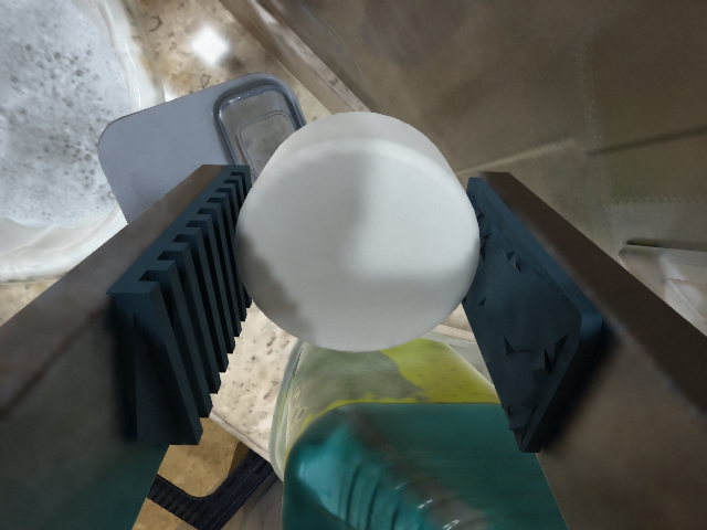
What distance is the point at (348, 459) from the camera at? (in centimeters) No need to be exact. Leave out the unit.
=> 21
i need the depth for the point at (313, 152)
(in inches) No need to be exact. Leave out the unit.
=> 2
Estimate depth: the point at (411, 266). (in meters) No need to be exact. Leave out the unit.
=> 0.06
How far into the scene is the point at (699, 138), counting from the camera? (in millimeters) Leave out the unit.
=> 130
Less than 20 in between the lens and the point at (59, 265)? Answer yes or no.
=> yes
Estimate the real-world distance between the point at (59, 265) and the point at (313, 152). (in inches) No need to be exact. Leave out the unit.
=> 17
